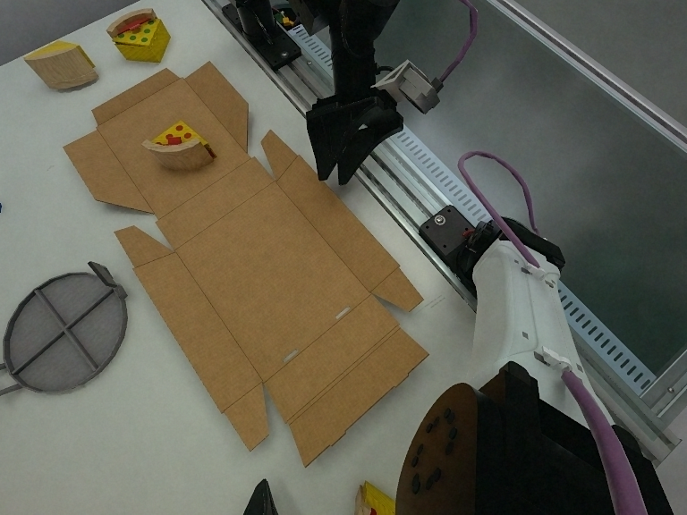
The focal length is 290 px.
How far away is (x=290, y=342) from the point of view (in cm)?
41.6

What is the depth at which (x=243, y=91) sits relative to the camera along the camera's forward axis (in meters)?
0.553

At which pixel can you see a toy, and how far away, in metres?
(173,131), 0.480 metres

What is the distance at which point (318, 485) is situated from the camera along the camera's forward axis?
0.368 m

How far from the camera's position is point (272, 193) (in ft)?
1.593

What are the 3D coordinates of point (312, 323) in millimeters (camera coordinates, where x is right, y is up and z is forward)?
(-45, -95, 423)

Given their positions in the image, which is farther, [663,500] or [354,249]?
[354,249]

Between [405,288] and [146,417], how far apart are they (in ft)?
1.283

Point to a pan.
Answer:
(48, 338)

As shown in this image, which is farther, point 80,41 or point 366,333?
point 80,41

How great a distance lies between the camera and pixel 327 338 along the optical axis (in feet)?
1.357

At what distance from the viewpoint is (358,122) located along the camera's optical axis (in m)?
0.352

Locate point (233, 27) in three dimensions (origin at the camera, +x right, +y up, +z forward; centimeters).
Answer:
(-22.4, 47.1, 59.9)

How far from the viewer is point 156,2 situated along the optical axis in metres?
0.628

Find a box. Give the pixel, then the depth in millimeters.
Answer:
(254,255), 455 millimeters

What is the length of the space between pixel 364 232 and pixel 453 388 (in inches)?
12.20

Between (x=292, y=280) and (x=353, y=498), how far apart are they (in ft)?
0.952

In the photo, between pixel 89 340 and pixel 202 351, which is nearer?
pixel 202 351

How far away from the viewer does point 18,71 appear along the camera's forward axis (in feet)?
1.899

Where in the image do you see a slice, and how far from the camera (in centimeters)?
[74, 69], 53.8 centimeters

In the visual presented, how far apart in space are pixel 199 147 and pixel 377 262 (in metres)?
0.333
